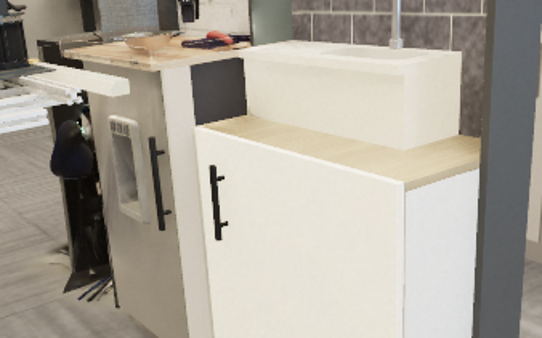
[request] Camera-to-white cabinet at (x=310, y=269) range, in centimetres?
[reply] approximately 102.1 cm
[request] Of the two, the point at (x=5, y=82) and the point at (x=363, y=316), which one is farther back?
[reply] the point at (x=5, y=82)
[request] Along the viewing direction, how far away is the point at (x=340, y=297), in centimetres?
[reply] approximately 97.7 cm
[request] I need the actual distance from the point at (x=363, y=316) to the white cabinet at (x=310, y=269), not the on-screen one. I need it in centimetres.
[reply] approximately 11.1 cm
